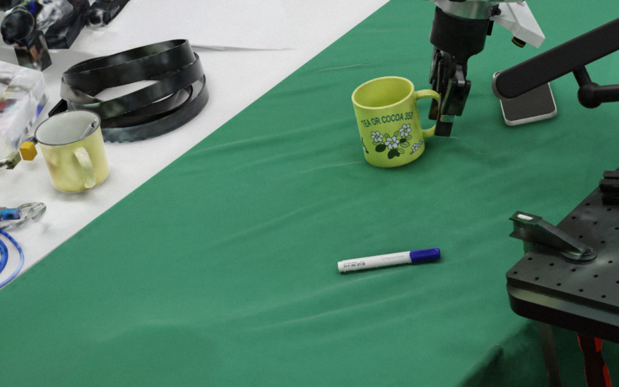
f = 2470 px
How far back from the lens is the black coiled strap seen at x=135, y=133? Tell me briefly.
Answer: I'd say 3.59 metres.
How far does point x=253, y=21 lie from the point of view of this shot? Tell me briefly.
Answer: 3.86 metres or so.
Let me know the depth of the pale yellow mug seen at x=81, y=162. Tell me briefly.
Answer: Roughly 3.44 metres from the viewpoint.
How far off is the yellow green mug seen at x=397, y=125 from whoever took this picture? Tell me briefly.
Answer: I'd say 3.32 metres.
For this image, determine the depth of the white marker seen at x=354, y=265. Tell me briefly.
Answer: 3.14 metres, roughly.
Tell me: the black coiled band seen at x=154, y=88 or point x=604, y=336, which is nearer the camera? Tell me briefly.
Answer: Point x=604, y=336 is in front.
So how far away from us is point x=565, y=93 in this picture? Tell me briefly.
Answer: Its depth is about 3.43 metres.
